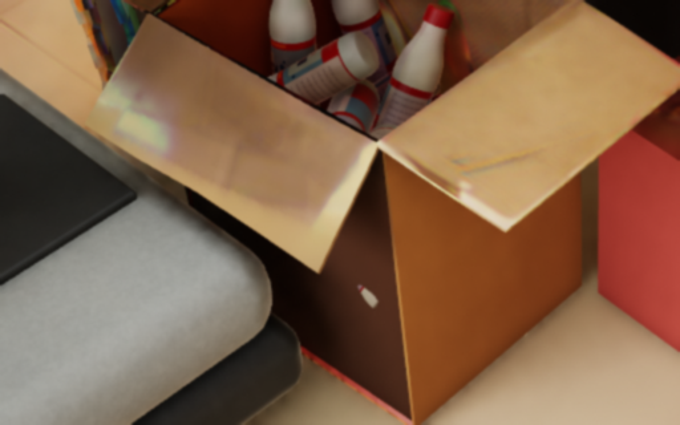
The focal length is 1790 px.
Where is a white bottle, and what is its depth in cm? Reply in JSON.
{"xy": [330, 77], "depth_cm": 150.3}
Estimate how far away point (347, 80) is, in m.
1.504
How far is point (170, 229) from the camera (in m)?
1.432
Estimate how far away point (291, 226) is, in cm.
131.4
